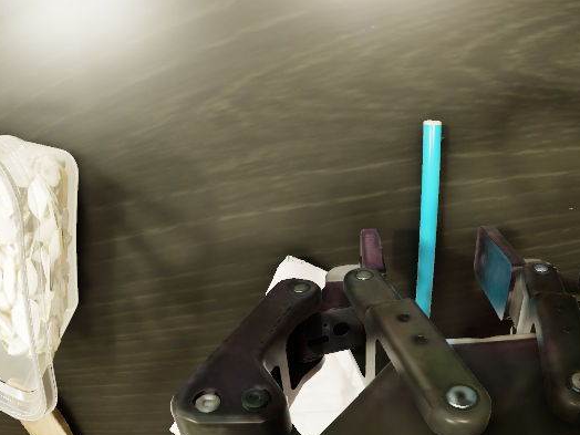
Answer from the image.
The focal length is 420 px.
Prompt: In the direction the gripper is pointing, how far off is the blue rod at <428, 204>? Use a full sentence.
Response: Projected onto the approach axis, the distance from the fingertips to the blue rod at <428, 204> comes to 11 mm.

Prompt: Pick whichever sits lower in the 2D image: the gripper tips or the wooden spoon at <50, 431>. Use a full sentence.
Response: In the 2D image, the wooden spoon at <50, 431> appears lower than the gripper tips.

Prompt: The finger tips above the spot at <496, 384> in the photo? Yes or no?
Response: Yes.

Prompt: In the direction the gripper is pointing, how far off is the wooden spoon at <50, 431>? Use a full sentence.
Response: Projected onto the approach axis, the distance from the fingertips to the wooden spoon at <50, 431> comes to 7 mm.

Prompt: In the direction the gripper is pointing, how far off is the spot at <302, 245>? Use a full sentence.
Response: Projected onto the approach axis, the distance from the fingertips to the spot at <302, 245> comes to 18 mm.

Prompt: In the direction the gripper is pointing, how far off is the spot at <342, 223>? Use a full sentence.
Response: Projected onto the approach axis, the distance from the fingertips to the spot at <342, 223> comes to 18 mm.

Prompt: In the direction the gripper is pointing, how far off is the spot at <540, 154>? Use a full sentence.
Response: Projected onto the approach axis, the distance from the fingertips to the spot at <540, 154> comes to 19 mm.

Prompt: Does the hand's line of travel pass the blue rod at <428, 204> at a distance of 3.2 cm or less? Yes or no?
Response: yes

